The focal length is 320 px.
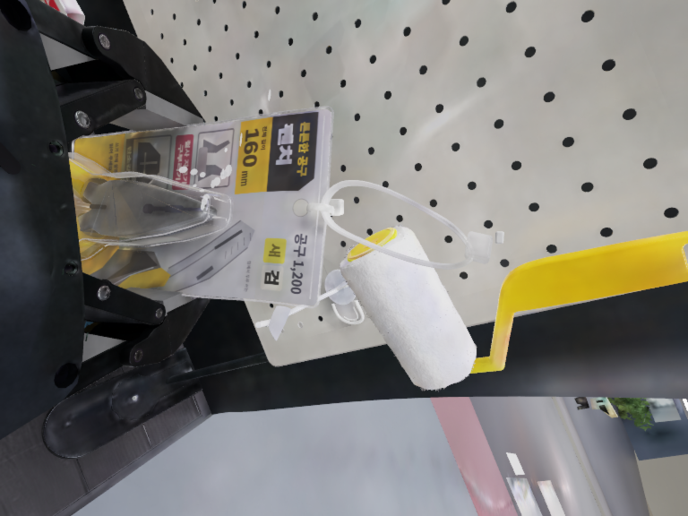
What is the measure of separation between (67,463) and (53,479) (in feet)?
0.06

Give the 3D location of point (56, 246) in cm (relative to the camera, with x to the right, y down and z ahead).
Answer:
(-5.8, -0.2, 6.6)

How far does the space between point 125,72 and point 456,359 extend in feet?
0.56

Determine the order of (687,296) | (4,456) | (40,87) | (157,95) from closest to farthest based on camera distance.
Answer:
1. (40,87)
2. (157,95)
3. (687,296)
4. (4,456)

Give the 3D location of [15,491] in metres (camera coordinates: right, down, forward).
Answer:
(-0.374, 0.266, 0.369)

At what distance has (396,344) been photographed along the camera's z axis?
0.522ft

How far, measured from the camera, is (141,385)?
19.36 inches

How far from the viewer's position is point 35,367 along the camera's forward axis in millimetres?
62

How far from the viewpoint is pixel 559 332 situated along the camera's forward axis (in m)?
0.26

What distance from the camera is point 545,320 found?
0.858 ft

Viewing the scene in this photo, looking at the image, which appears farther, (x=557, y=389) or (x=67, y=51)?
(x=557, y=389)

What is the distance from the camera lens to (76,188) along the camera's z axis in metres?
0.14

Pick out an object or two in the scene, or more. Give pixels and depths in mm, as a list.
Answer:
- paint roller (425, 354): 155 mm
- yellow handled pliers (168, 211): 120 mm

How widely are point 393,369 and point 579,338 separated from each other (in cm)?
17.4

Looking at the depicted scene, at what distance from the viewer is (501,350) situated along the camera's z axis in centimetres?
16.2

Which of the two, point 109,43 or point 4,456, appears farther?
point 4,456

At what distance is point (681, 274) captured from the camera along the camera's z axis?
4.57 inches
